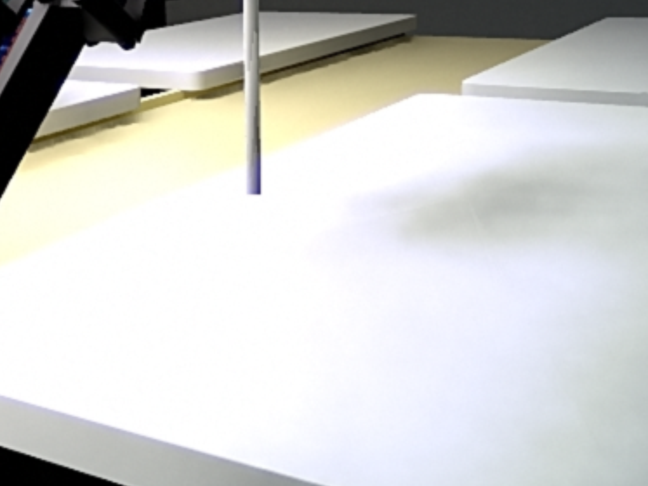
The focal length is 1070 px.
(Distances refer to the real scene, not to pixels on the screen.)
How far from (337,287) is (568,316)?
175mm

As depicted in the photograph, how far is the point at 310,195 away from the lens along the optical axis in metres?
1.152

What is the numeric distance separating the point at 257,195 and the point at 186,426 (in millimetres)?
540

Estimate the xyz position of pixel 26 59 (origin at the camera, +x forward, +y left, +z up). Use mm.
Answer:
(369, 106, 66)

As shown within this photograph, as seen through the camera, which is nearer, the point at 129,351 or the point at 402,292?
the point at 129,351

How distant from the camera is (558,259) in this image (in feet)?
3.122

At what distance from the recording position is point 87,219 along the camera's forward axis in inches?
50.04

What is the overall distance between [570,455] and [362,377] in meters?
0.144

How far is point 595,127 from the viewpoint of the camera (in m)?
1.505

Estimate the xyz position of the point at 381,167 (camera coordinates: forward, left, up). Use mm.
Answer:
(1277, -65, 90)

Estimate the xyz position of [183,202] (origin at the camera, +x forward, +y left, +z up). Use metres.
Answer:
(1.122, 0.149, 0.043)

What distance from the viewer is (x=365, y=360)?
28.98 inches

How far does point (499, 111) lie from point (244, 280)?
0.832 m

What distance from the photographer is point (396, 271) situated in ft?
2.999

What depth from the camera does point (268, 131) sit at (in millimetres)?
1794

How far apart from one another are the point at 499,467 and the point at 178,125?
1.325 m

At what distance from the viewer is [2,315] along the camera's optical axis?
2.623 feet

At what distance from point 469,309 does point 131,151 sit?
92.3 centimetres

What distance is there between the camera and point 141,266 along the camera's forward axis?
91.6 cm
